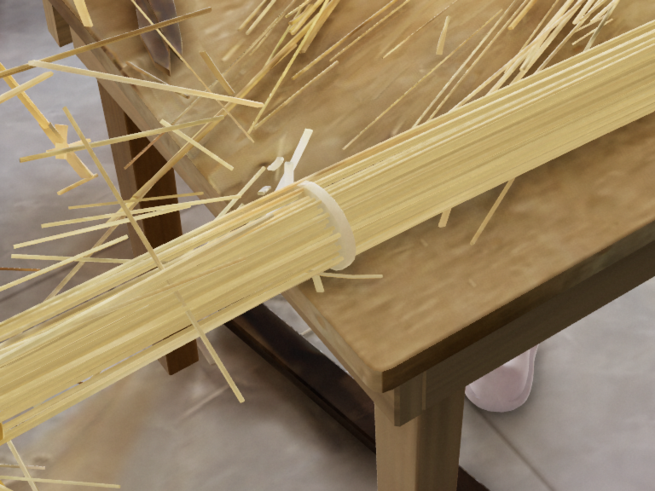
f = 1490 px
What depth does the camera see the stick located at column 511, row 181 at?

Depth: 77.4 cm.

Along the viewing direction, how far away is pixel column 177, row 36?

I'd estimate 85.8 cm.

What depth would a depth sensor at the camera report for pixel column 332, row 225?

Estimated at 71.6 cm.

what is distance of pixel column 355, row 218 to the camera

About 71.9 cm from the camera.

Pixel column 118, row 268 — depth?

Maybe 69.3 cm.

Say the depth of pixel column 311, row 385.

119.2 cm.

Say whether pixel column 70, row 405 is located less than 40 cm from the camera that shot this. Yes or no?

no

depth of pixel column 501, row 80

That's 82.2 cm.

